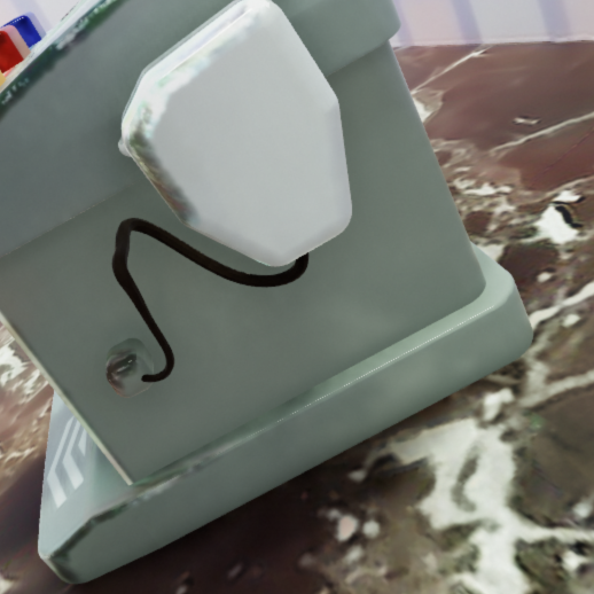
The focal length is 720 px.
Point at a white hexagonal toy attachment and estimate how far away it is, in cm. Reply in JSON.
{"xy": [266, 126], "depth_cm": 15.7}
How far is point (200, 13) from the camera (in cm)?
17.7
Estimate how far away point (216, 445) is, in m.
0.229
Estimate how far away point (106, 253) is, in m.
0.202
